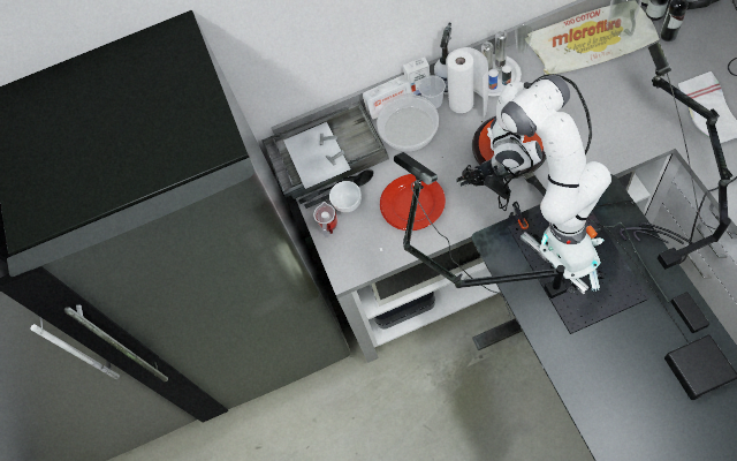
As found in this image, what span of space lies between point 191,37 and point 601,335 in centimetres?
170.1

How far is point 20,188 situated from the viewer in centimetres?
215.2

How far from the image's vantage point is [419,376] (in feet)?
11.559

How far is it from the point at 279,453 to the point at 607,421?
5.682 ft

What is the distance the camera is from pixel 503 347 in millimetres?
3532

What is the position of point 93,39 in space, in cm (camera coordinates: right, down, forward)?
(-91.1, -63.2, 235.5)

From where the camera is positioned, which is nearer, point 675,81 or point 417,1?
point 417,1

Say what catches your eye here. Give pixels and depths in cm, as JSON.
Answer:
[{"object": "yellow printed cloth", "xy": [565, 39], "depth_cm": 317.9}, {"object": "grey tray", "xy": [352, 134], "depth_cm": 304.6}, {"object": "white paper towel roll", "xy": [476, 70], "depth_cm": 299.2}, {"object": "grinder", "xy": [503, 36], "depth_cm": 296.0}, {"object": "white board", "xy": [308, 145], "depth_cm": 303.4}, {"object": "large plastic bowl", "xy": [399, 122], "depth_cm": 308.0}]

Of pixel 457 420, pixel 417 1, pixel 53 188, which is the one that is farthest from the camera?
pixel 457 420

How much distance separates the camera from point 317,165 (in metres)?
2.964

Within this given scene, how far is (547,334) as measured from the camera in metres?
2.444

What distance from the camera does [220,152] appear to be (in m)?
2.106

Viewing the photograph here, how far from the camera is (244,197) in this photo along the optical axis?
2.111 m

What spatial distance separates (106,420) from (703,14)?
316.0 cm

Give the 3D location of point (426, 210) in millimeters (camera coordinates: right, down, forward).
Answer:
(235, -82, 2876)

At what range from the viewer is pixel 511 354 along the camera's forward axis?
351.1 centimetres

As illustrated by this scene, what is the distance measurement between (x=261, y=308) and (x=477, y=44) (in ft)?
4.846

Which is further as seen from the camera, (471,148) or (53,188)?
(471,148)
